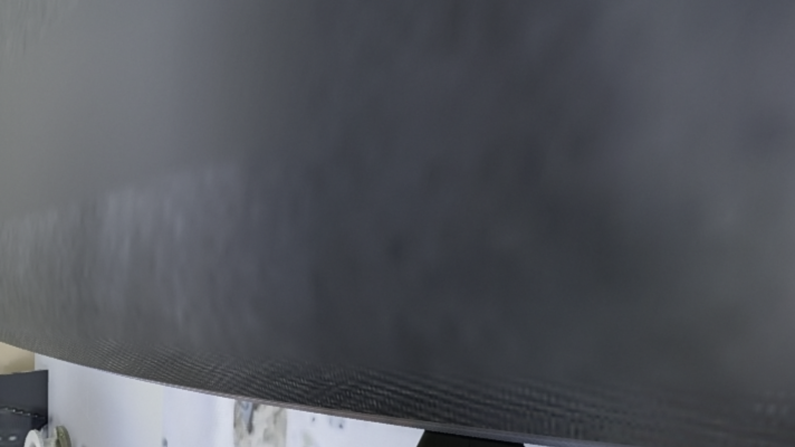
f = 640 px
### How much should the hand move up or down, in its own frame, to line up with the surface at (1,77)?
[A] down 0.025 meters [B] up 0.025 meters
B

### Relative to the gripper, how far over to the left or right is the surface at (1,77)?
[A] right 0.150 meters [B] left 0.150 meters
B

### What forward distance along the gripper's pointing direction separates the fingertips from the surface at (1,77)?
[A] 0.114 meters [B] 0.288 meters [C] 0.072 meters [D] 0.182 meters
A

